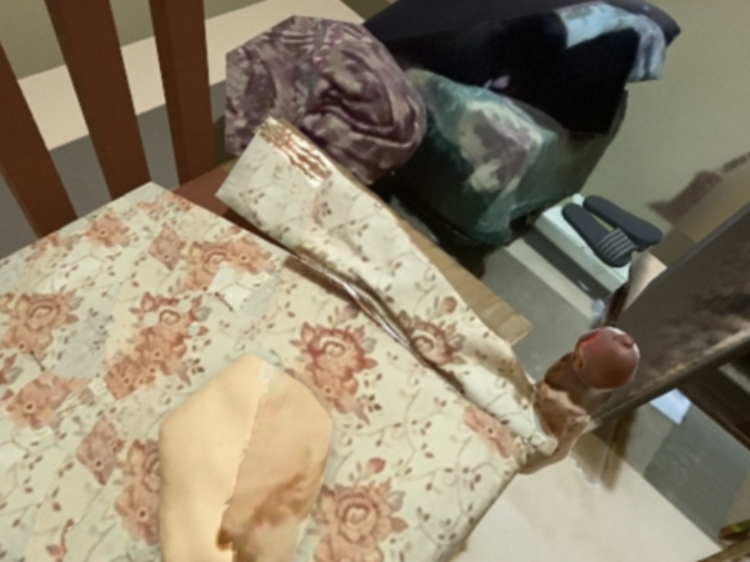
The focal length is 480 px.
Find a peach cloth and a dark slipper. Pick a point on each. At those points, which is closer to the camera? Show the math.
Peach cloth: pixel (268, 476), depth ≈ 43.0 cm
Dark slipper: pixel (605, 241), depth ≈ 120.6 cm
Depths: 43.0 < 120.6
Answer: peach cloth
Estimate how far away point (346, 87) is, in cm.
96.4
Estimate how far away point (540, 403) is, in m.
0.548
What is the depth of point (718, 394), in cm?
115.2
